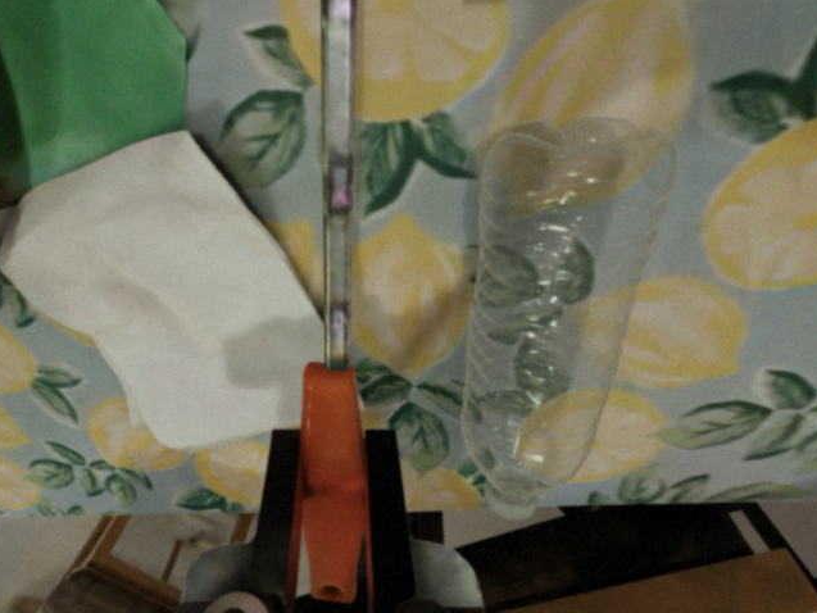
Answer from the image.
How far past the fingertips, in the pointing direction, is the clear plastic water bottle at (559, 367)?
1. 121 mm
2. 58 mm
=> 2. 58 mm
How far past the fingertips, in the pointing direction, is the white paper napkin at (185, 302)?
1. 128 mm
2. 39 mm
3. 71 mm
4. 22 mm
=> 1. 128 mm
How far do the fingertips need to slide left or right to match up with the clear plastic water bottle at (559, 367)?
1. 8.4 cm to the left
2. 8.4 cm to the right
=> 2. 8.4 cm to the right
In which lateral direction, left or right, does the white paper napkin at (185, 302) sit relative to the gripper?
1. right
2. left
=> 2. left
